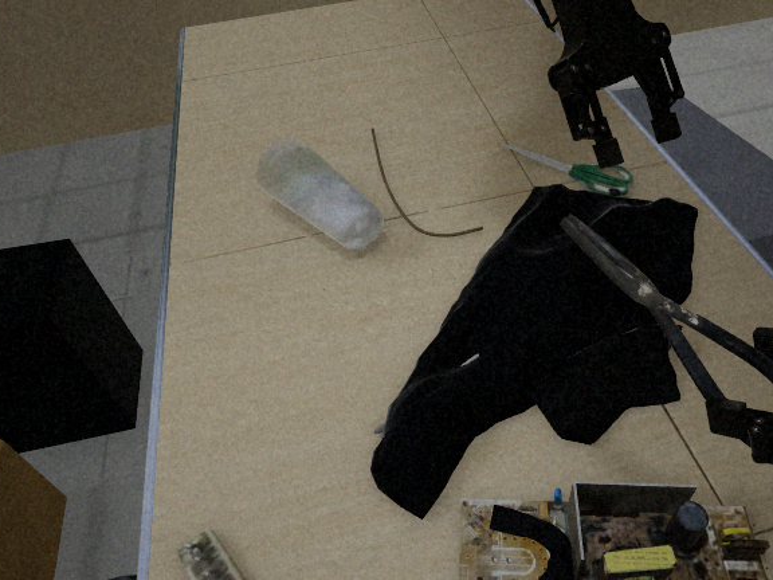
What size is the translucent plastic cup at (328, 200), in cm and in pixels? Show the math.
Real size ≈ 16.1 cm
Opposite edges: (264, 152), (378, 237)
Size in the image = sqrt((378 - 264)^2 + (237 - 152)^2) = 142 px
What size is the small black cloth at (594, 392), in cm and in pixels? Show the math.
Real size ≈ 12.0 cm
Opposite edges: (546, 417), (668, 356)
Size in the image = sqrt((668 - 546)^2 + (417 - 356)^2) = 136 px
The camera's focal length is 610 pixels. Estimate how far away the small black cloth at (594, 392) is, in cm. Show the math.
Distance = focal length * real size / size in the image = 610 * 12.0 / 136 = 53.8 cm
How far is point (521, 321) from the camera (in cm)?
54.4
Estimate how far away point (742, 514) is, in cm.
44.2
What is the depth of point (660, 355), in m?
0.526
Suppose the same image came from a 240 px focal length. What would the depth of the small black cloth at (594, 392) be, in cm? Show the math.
Distance = focal length * real size / size in the image = 240 * 12.0 / 136 = 21.2 cm
